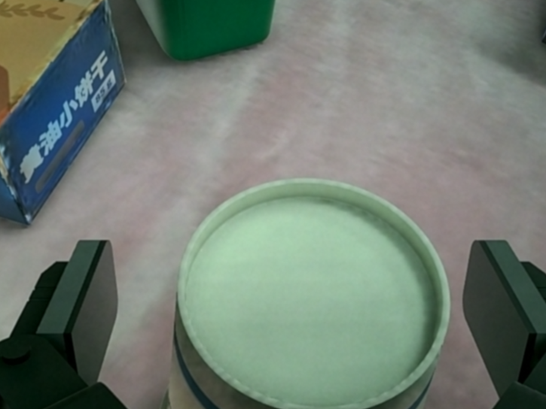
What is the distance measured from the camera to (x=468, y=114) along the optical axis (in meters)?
0.319

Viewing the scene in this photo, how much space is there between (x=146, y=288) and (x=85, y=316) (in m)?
0.118

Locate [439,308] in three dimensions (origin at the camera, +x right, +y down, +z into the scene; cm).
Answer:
(3.2, 2.0, 13.1)

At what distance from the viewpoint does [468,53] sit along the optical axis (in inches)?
13.64

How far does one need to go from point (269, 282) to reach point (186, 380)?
2.5 cm

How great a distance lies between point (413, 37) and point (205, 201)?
150 millimetres

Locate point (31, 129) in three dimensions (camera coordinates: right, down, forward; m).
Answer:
(-0.089, -0.028, 0.250)

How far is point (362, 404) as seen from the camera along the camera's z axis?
0.377 feet

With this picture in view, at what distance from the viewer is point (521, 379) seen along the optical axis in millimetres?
133

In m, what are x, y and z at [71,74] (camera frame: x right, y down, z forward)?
(-0.080, -0.052, 0.269)

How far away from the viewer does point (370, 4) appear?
1.208 ft

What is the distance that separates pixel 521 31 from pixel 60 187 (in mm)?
247

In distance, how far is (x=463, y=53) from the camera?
13.65 inches

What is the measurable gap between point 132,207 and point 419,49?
0.555 ft

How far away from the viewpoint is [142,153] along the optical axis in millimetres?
295

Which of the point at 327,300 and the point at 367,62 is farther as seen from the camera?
the point at 367,62

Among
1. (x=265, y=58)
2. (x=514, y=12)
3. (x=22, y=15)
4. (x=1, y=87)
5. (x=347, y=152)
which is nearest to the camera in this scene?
(x=1, y=87)

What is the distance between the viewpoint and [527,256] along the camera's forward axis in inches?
10.69

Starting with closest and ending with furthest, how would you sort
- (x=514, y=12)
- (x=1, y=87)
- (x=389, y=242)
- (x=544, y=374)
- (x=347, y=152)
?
(x=544, y=374) → (x=389, y=242) → (x=1, y=87) → (x=347, y=152) → (x=514, y=12)

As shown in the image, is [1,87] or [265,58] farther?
[265,58]

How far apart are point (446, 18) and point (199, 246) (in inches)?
10.72

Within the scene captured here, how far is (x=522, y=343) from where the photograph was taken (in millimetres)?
131

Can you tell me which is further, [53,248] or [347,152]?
[347,152]
